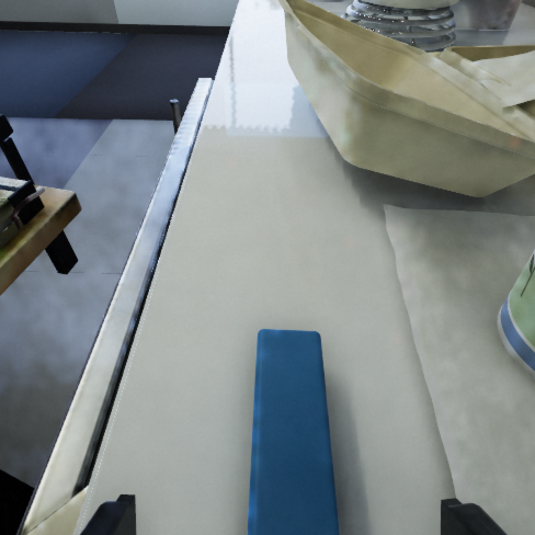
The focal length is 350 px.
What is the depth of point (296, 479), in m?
0.098
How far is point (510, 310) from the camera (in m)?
0.150
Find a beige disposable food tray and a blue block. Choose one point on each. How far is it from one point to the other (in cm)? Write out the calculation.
Beige disposable food tray: at (391, 113), depth ≈ 16.8 cm
Blue block: at (300, 452), depth ≈ 10.3 cm
Offset in the image plane ≈ 13.9 cm
Depth offset = 16.8 - 10.3 = 6.5 cm
Total distance = √(offset in the image plane² + depth offset²) = √(13.9² + 6.5²) = 15.3 cm
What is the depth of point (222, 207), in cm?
22.5
